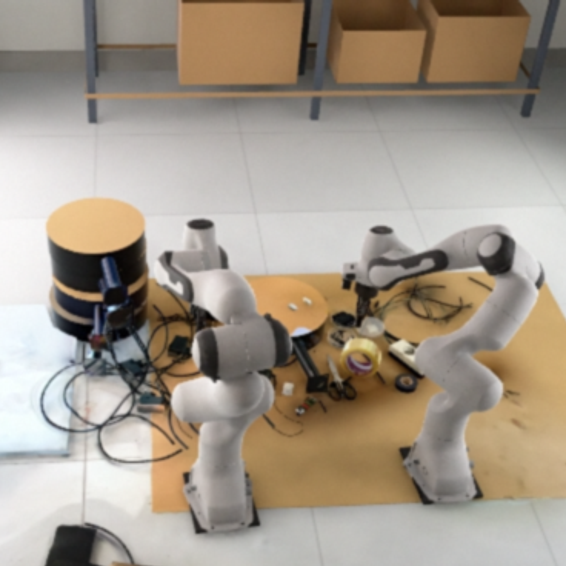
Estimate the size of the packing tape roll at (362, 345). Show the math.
Actual span: about 12.8 cm
Edges: (354, 376), (367, 338)
Span in pixels = sqrt((367 - 354)^2 + (376 - 338)^2) = 40 px
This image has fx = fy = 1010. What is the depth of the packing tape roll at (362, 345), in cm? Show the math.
Depth = focal length * actual span / span in pixels = 1010 * 12.8 / 40 = 323.2 cm
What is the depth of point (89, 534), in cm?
257.9
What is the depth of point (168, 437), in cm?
285.7
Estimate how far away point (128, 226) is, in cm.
311.3
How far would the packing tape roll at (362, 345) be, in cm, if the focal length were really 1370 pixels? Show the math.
Depth = focal length * actual span / span in pixels = 1370 * 12.8 / 40 = 438.4 cm
